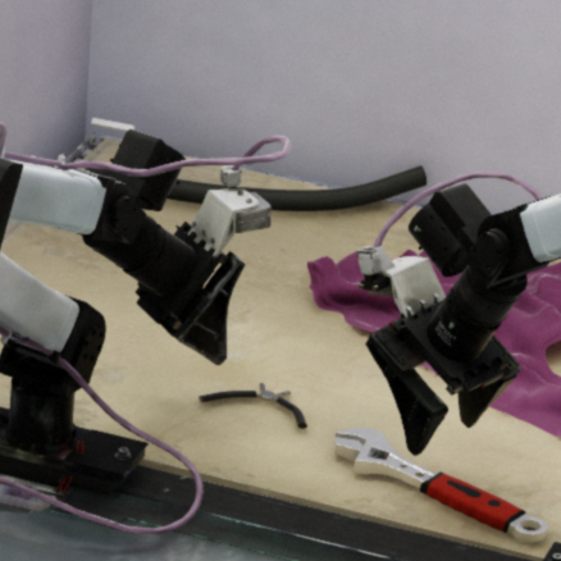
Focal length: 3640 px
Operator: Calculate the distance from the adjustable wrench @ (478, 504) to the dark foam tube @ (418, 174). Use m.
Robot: Estimated: 0.72 m.
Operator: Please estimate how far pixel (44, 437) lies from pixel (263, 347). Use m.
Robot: approx 0.38 m
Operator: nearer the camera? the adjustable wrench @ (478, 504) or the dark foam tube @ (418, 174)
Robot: The adjustable wrench, it seems.
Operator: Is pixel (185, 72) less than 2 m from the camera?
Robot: no
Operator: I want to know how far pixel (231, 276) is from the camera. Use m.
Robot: Its depth is about 3.58 m.
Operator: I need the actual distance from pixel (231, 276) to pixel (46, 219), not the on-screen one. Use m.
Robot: Just about 0.27 m.
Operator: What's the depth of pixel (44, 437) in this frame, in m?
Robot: Estimated at 3.50 m.
